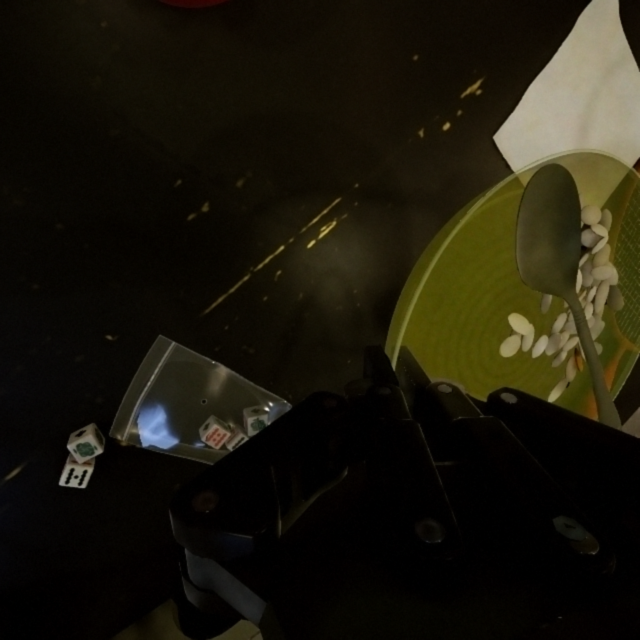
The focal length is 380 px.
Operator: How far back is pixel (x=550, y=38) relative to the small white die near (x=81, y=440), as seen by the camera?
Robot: 8.0 cm
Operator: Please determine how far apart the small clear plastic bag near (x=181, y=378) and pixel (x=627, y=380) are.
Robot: 58.6 cm
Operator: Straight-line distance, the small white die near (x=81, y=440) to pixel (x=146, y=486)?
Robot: 6.8 cm
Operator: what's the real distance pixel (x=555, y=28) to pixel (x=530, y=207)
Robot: 26.3 cm
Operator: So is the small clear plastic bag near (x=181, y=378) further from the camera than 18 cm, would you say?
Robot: Yes
